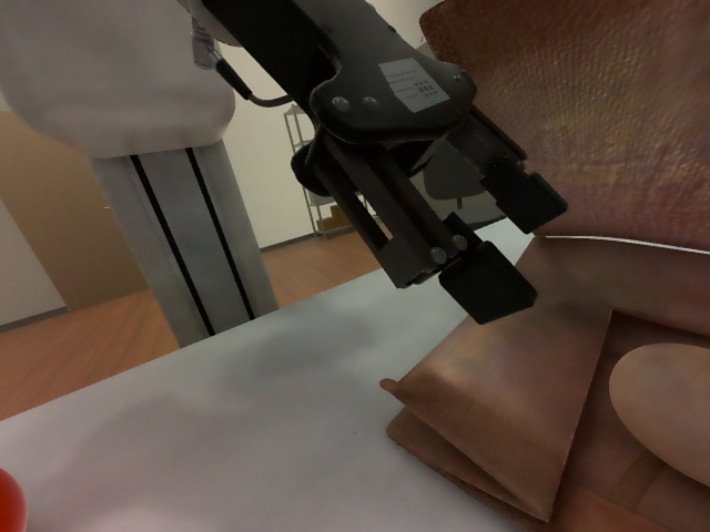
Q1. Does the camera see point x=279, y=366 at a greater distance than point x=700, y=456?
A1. yep

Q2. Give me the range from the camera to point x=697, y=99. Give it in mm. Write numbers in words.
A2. one hundred six millimetres

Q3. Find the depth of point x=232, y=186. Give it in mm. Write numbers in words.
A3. five hundred fifteen millimetres

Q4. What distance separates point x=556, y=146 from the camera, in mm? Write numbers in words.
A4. one hundred fifty-seven millimetres

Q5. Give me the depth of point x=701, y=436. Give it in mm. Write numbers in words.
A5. ninety-seven millimetres

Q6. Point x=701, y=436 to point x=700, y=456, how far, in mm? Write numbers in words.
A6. eight millimetres

